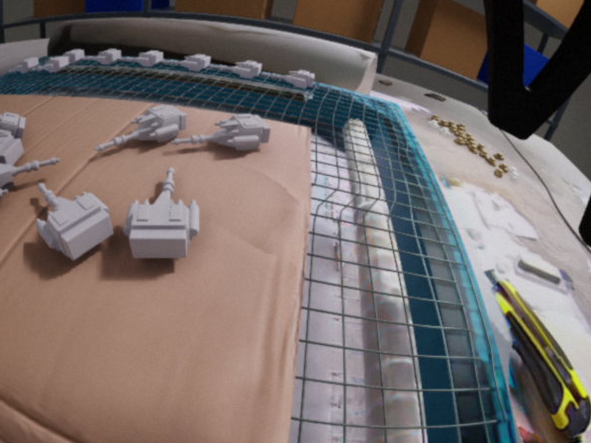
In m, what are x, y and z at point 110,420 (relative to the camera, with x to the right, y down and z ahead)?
(-0.059, 0.064, 0.075)

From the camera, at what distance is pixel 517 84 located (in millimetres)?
67

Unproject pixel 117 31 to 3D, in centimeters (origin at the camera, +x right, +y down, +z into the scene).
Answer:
(-29.3, -31.3, 39.7)

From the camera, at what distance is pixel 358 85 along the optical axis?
433mm

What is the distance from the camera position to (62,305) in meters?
0.100

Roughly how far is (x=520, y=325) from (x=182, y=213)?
0.776ft

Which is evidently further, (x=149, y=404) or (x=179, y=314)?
(x=179, y=314)

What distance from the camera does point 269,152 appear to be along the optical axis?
22.0cm

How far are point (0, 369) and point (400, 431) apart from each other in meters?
0.155

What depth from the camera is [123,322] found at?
0.104 metres

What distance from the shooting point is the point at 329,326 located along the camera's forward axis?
18.4cm

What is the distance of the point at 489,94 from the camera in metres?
0.073

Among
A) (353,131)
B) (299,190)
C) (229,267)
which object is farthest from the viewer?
(353,131)

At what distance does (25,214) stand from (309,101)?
14.33 inches

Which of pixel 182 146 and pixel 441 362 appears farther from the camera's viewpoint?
pixel 182 146

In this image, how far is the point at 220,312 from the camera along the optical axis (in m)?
0.118

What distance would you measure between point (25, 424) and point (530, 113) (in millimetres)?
186
